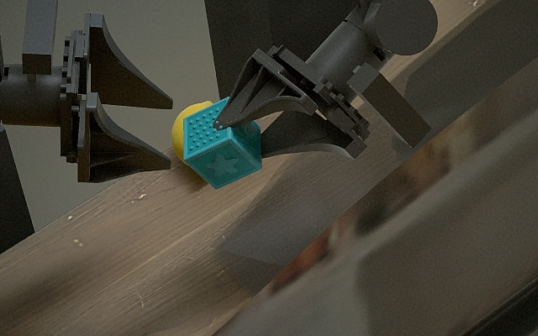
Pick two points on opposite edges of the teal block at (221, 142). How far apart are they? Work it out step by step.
Physical size: about 7.5 cm
Opposite edges: (205, 107), (238, 179)
Apparent size = sqrt((238 - 205)^2 + (179 - 107)^2) = 79 px
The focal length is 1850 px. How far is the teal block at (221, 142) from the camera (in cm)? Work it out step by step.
Distance = focal length * physical size / apparent size = 1850 * 7.5 / 79 = 175.6 cm
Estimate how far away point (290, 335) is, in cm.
76.7
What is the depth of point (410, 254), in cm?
80.4
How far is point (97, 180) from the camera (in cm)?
169.1
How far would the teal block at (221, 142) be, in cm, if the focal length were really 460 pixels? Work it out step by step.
Distance = focal length * physical size / apparent size = 460 * 7.5 / 79 = 43.7 cm
